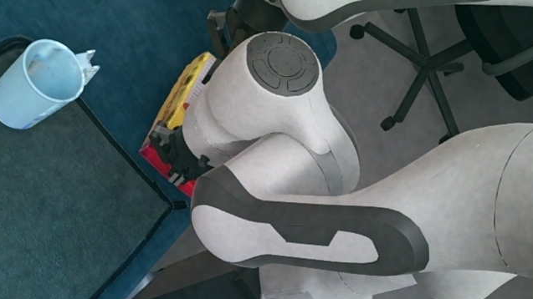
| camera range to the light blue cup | 899 mm |
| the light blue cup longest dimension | 120 mm |
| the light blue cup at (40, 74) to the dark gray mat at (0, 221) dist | 189 mm |
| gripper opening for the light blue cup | 74 mm |
